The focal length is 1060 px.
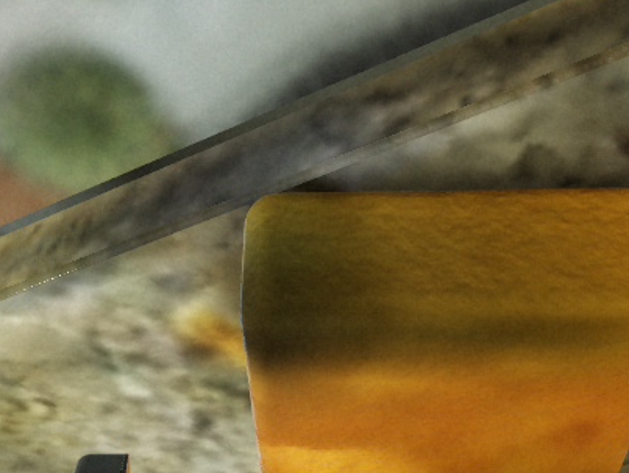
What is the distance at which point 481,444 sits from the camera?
0.203 meters

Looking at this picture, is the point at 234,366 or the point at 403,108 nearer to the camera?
the point at 403,108

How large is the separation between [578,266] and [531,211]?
0.043 feet

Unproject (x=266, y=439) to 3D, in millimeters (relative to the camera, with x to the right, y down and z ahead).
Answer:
(-9, 39, 204)

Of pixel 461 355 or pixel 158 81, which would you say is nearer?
pixel 461 355

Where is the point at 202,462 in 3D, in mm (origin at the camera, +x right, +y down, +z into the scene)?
(-29, 57, 271)

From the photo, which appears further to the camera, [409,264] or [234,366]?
[234,366]

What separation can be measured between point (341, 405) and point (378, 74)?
6.0 cm

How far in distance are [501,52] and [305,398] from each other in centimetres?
6.9

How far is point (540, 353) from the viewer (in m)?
0.178

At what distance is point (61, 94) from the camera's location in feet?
0.805

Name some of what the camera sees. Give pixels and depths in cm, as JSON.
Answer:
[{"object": "orange sponge", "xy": [537, 376], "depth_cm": 18.4}]

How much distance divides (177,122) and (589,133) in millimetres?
82

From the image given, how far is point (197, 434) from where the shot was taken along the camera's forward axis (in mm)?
259

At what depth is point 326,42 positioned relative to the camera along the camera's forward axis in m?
0.203

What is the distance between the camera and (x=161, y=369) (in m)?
0.236

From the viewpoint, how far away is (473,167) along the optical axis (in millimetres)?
184

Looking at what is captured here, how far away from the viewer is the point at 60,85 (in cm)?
24.8
